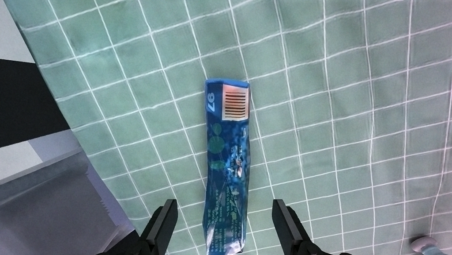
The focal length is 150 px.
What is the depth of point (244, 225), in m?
0.18
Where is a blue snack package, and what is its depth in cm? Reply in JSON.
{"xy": [225, 148], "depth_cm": 16.4}
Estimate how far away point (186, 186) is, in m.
0.22
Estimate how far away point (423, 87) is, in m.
0.18
